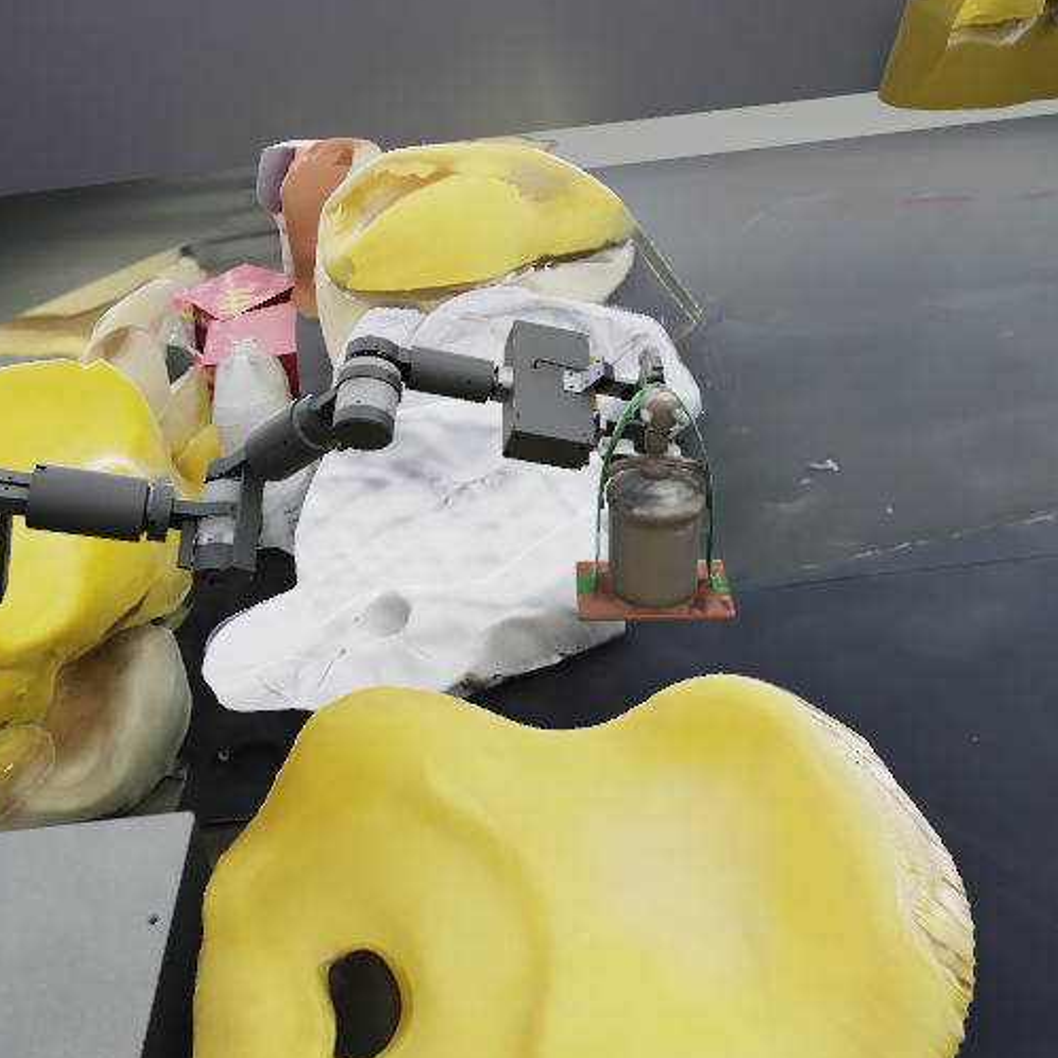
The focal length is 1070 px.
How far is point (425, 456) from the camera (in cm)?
155.6
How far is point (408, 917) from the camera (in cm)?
96.5
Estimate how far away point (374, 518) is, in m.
1.54
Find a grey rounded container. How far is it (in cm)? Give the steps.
Location: (651, 486)
Edges: (642, 354), (656, 620)
Span in pixels = sqrt((656 - 642)**2 + (620 - 354)**2) = 266 px
Real span ~ 27.4 cm
Distance = focal length * real span / span in pixels = 1070 * 27.4 / 266 = 110.2 cm
